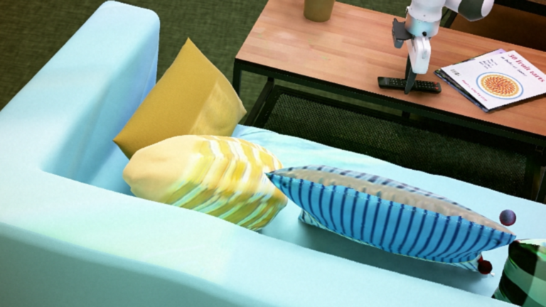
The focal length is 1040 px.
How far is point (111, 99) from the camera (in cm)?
239.2
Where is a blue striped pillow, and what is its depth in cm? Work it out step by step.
Pixel: (448, 234)
Edges: (268, 178), (496, 248)
Apparent span = √((496 - 268)² + (248 - 178)²) = 239 px
Actual span ≈ 44.2 cm
Depth = focal length · actual span / apparent span = 1040 · 44.2 / 239 = 192.3 cm
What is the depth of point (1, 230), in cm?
189.8
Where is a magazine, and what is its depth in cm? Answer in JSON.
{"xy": [500, 84], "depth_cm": 287.7}
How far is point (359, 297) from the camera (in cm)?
185.1
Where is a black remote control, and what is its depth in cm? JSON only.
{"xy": [402, 86], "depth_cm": 280.5}
